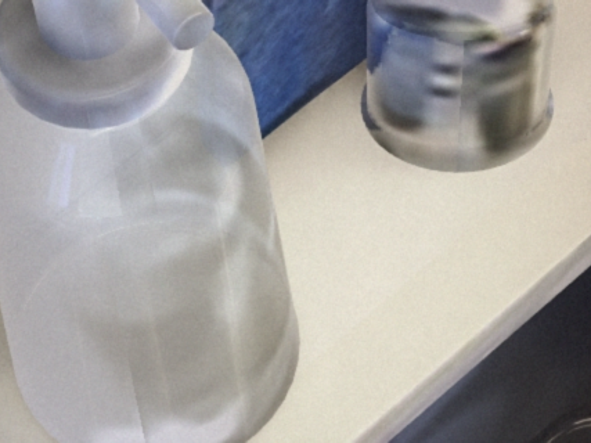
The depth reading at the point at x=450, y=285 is 58.5 centimetres.
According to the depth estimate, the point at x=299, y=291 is 58.4 centimetres from the camera.
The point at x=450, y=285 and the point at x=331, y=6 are 7.4 centimetres apart.
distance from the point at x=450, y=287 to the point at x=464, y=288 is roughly 0.3 centimetres
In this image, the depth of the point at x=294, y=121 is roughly 60.9 centimetres.
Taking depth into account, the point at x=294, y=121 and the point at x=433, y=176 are 3.9 centimetres apart.
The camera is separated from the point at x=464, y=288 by 58.4 centimetres.
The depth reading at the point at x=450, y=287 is 58.4 centimetres.
